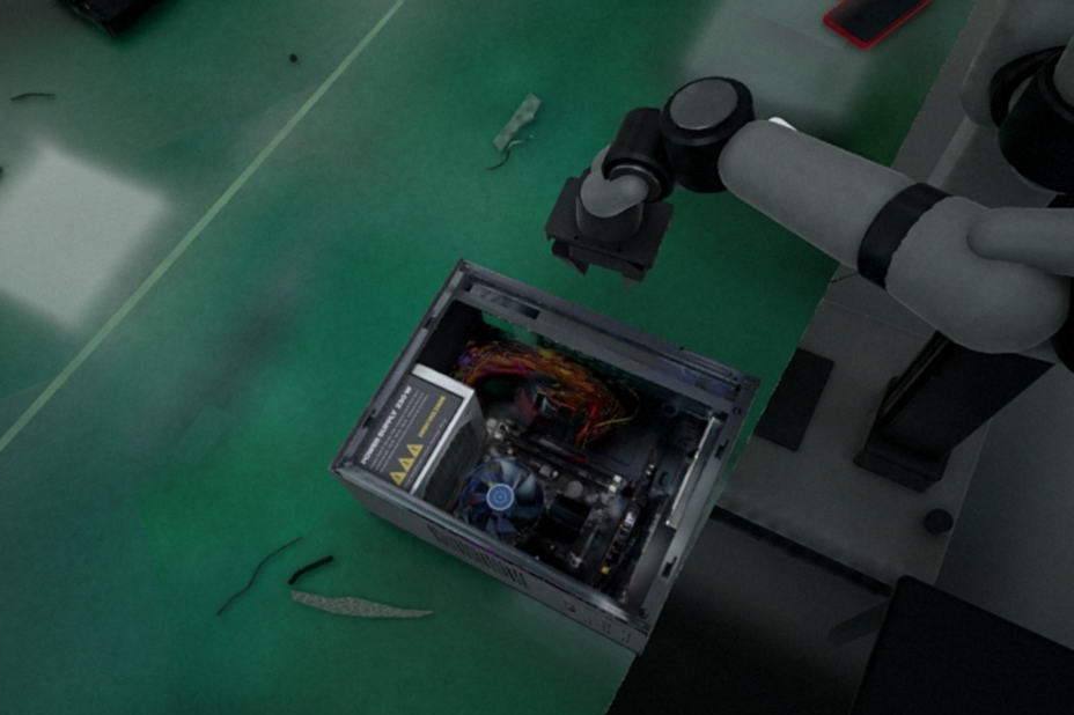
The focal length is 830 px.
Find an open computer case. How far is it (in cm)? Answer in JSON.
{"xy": [595, 558], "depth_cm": 91.1}
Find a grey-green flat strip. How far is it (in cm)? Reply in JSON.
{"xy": [499, 141], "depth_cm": 119.5}
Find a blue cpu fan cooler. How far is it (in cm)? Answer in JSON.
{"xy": [515, 505], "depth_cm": 89.3}
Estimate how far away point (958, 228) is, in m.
0.450
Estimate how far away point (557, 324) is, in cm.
87.8
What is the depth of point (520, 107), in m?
1.216
